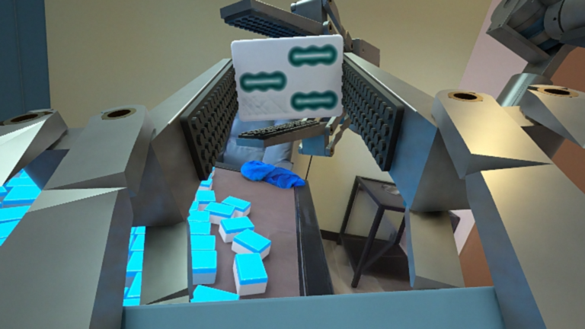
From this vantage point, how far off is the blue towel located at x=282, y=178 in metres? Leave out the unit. 0.682
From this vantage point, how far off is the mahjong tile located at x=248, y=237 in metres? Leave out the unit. 0.378
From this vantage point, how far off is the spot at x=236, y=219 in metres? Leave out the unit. 0.422
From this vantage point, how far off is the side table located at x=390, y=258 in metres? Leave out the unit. 1.640
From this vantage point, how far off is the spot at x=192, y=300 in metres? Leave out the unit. 0.251
